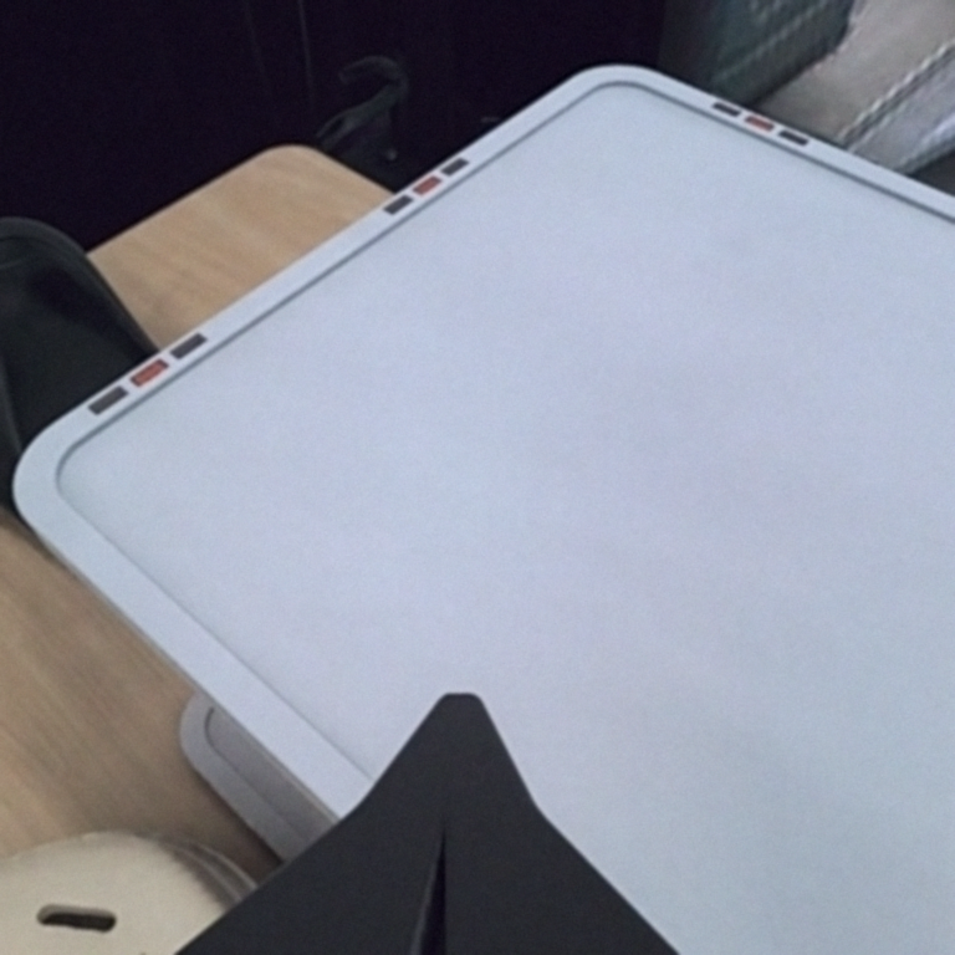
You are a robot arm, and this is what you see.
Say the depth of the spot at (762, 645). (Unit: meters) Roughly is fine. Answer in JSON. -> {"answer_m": 0.20}
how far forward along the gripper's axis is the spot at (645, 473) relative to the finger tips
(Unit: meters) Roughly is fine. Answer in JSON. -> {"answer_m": 0.12}
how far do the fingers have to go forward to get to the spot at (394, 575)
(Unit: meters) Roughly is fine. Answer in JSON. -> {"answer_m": 0.09}
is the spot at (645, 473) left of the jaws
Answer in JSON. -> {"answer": false}
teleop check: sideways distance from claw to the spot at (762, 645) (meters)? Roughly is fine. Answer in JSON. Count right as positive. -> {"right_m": 0.06}
